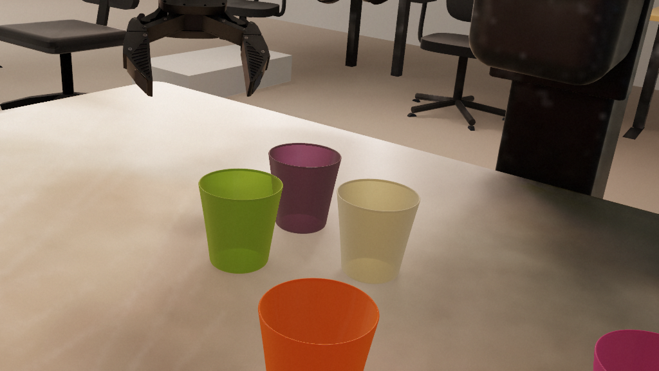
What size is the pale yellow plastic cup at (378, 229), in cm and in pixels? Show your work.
Real size ≈ 10.7 cm
Opposite edges: (378, 179), (378, 284)
Size in the image = 284 - 179 = 105 px
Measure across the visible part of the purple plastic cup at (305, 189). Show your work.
Real size ≈ 10.8 cm
Opposite edges: (305, 142), (305, 233)
Size in the image = 233 - 142 = 91 px
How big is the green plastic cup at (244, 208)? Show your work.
Real size ≈ 10.7 cm
Opposite edges: (238, 168), (254, 271)
Size in the image = sqrt((254 - 238)^2 + (271 - 168)^2) = 104 px
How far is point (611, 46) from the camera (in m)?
0.747
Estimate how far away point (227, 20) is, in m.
0.788
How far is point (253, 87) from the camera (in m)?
0.760
